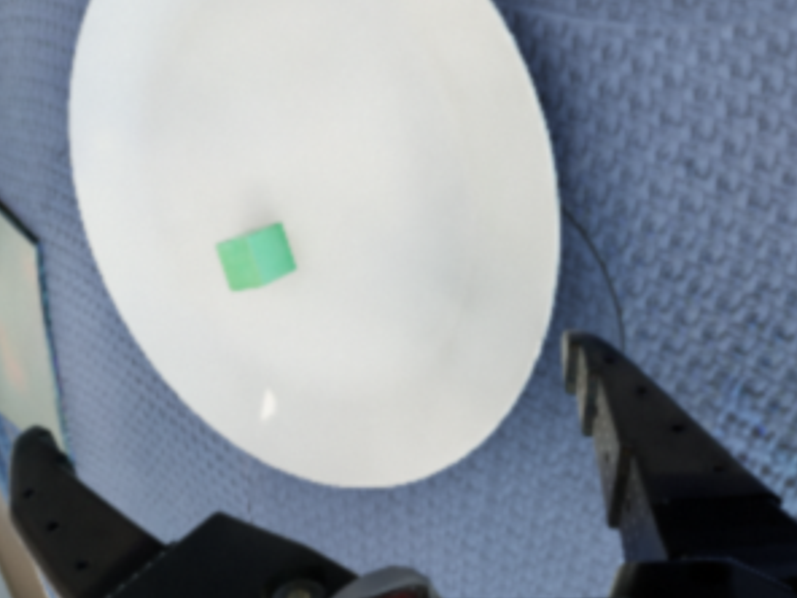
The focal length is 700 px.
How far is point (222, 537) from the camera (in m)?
0.06
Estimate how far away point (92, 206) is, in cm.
31.0
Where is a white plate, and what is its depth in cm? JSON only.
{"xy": [195, 84], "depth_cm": 26.2}
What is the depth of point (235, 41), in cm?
24.3
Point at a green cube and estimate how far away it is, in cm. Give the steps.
Location: (249, 257)
Endpoints: (223, 269), (290, 247)
Apparent size = sqrt((290 - 223)**2 + (269 - 247)**2) = 71 px
True size ~ 2.8 cm
Depth = focal length * true size / apparent size = 700 * 2.8 / 71 = 27.6 cm
